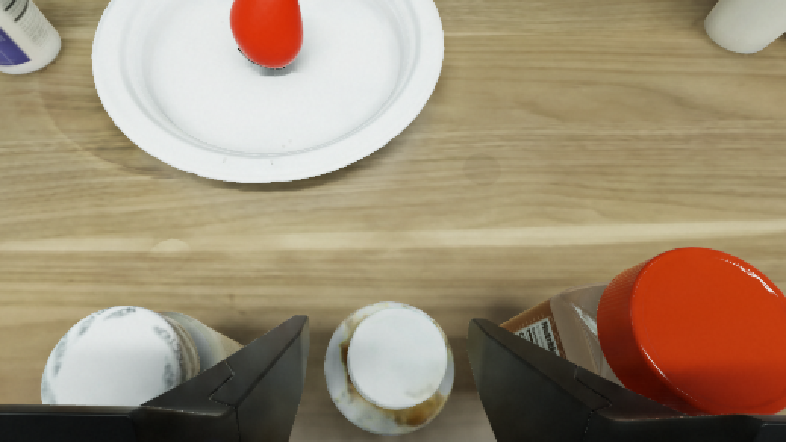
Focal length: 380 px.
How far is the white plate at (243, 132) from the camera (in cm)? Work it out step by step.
Physical size ≈ 21.4 cm
Opposite edges: (92, 52), (443, 52)
Size in pixels = 443 - 92 = 351 px
Distance = focal length * physical size / size in pixels = 380 * 21.4 / 351 = 23.2 cm
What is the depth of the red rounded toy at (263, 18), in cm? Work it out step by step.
Physical size ≈ 4.3 cm
Opposite edges: (230, 25), (301, 11)
Size in pixels = sqrt((301 - 230)^2 + (25 - 11)^2) = 72 px
Distance = focal length * physical size / size in pixels = 380 * 4.3 / 72 = 22.7 cm
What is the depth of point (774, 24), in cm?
24.5
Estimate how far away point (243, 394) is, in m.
0.063
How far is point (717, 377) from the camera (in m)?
0.089
